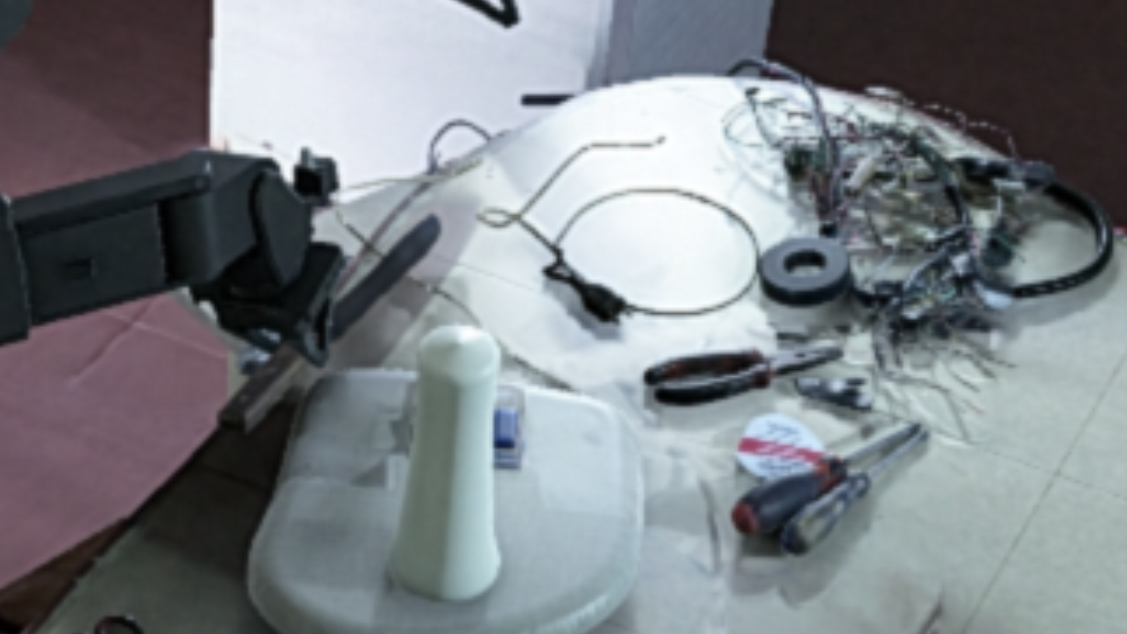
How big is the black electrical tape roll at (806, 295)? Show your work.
Physical size ≈ 7.2 cm
Edge pixels: (760, 271), (850, 271)
Size in the image = 850 − 760 = 90 px
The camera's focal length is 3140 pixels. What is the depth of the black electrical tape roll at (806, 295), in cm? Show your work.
Depth = focal length × physical size ÷ size in the image = 3140 × 7.2 ÷ 90 = 251.2 cm
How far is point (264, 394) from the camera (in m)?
2.276
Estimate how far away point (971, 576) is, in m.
2.301
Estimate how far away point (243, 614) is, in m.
2.224
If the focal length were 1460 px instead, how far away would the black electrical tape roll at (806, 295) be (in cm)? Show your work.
Depth = focal length × physical size ÷ size in the image = 1460 × 7.2 ÷ 90 = 116.8 cm
